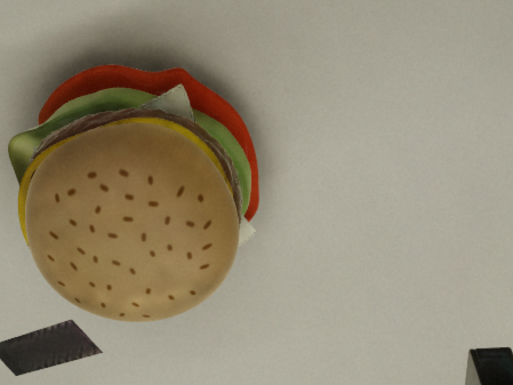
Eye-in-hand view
Prompt: In 3D, how far are the fingertips from the toy hamburger? Answer in cm.
Response: 11.1 cm

